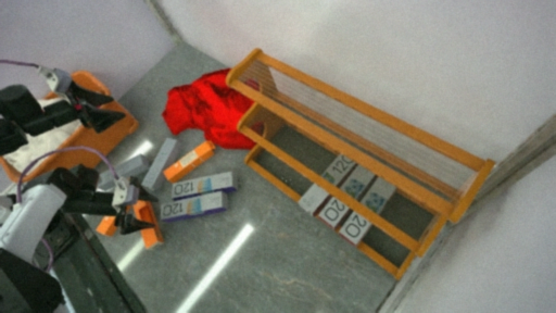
At what distance from the camera does the brown wooden shelf at (x=352, y=142) appear? Measure in inches. Answer in a sentence. -> The camera is separated from the brown wooden shelf at (x=352, y=142) by 19.0 inches.
Checking: how far is the orange box at (x=174, y=172) from my camera right now? Measure in inches. Answer in a sentence. -> The range from the camera to the orange box at (x=174, y=172) is 34.1 inches.
i need the depth for the surface at (x=292, y=71)
Measure in inches. Answer in a sentence. -> Looking through the camera, the surface at (x=292, y=71) is about 22.8 inches away.
